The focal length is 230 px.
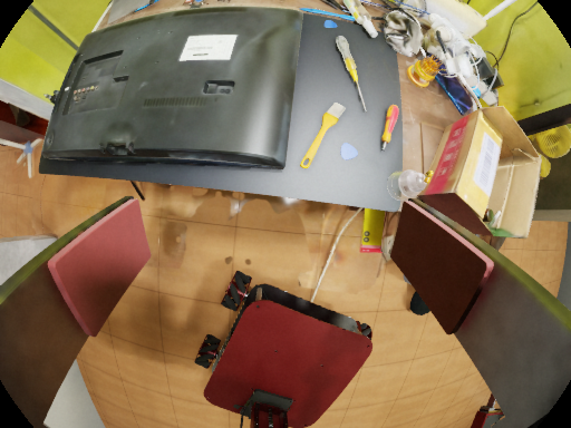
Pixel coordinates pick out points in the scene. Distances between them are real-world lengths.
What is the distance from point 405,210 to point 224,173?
0.311 metres

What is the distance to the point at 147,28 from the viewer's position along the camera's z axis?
28.1 centimetres

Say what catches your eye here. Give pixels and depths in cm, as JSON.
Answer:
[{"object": "desk mat", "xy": [326, 81], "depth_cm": 35.3}, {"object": "crumpled grey rag", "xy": [406, 37], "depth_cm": 33.4}, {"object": "black monitor", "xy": [180, 163], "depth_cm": 32.6}]

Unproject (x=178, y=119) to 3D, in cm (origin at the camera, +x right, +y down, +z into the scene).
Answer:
(-15.6, -13.8, 28.9)

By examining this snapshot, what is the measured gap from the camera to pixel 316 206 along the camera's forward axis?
1.075 meters

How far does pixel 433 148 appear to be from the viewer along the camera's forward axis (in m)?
0.371

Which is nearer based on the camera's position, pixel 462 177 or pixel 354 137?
pixel 462 177

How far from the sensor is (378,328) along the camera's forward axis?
1109 mm

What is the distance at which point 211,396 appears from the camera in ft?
2.332

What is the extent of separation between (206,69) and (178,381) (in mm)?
1547

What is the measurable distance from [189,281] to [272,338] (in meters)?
0.541

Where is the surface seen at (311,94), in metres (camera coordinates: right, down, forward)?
(0.045, -0.206, 0.352)

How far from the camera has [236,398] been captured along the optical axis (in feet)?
2.356

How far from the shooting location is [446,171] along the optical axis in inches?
12.12

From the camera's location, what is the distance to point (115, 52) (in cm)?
28.1

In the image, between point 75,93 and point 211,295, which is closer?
point 75,93

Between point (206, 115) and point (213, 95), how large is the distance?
3.4cm

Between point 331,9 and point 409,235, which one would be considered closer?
point 409,235
